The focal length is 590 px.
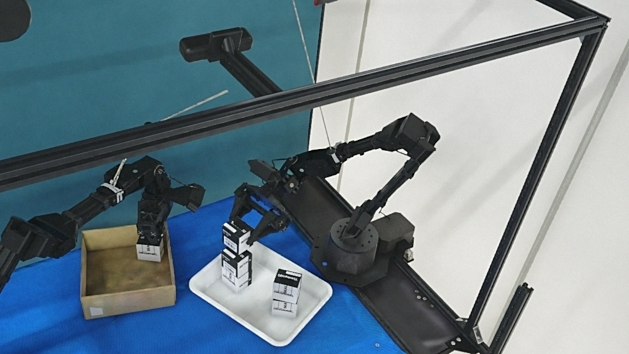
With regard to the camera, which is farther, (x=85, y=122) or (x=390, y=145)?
(x=85, y=122)

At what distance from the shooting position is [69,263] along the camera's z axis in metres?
1.48

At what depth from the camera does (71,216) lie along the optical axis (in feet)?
3.83

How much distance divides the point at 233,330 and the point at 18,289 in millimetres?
522

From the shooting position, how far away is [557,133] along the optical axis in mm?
1043

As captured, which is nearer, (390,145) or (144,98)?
(390,145)

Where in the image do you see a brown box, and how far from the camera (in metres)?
[109,281], 1.442 metres

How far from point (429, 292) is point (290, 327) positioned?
368mm

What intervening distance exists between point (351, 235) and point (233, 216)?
28.7 centimetres

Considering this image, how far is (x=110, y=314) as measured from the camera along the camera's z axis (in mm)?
1365

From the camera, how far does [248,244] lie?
136.8 centimetres

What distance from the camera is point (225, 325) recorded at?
54.26 inches

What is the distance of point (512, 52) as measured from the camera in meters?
0.82

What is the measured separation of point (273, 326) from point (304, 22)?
77.4cm

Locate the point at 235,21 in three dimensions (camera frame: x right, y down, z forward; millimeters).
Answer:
(-190, -374, 1422)

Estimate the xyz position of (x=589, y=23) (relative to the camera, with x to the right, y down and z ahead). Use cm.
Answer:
(41.6, -23.2, 89.0)

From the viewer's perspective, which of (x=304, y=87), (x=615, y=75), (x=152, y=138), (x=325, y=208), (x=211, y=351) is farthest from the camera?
(x=325, y=208)

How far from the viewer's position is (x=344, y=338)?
1.38 m
